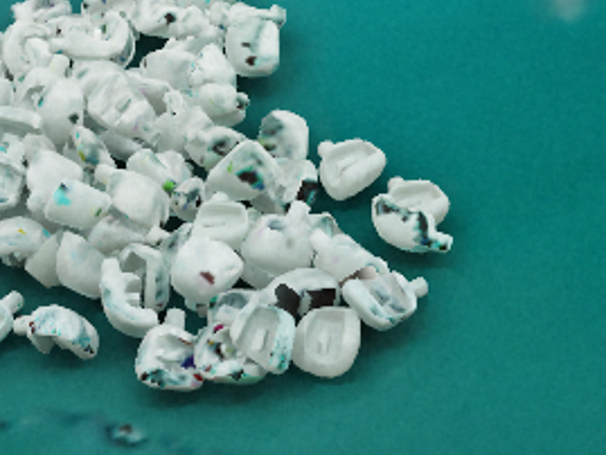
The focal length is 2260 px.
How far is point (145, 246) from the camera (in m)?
0.409
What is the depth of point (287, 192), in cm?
42.0
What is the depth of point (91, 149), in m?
0.426
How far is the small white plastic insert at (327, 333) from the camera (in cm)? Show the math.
Physical size ≈ 1.3 cm
Edges: (320, 375), (332, 306)
Size in pixels = √((332 − 320)² + (375 − 306)²) = 70 px
Depth = focal length × physical size ÷ size in pixels = 2260 × 1.3 ÷ 70 = 42.0 cm
